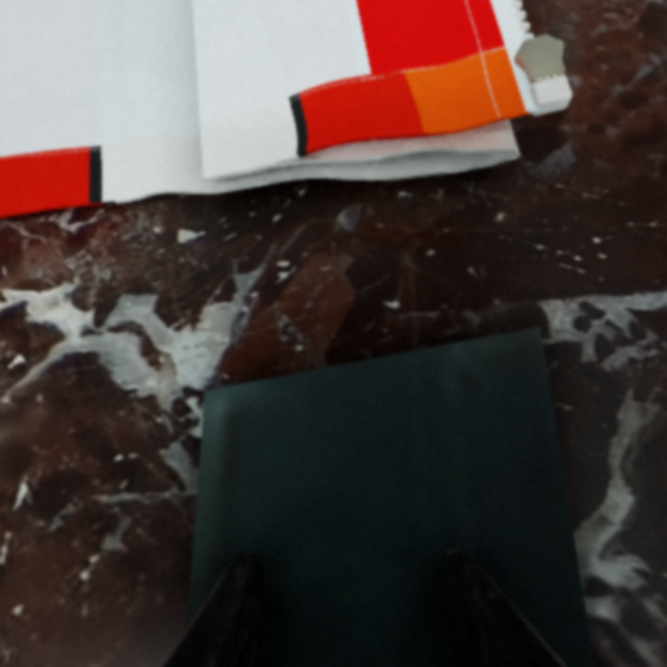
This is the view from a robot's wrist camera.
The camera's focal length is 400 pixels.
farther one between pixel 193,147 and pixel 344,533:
pixel 193,147
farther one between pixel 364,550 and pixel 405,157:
pixel 405,157
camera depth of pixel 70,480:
10.4 cm
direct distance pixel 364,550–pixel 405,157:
11.1 cm
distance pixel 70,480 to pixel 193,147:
10.2 cm
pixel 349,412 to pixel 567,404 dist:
6.1 cm
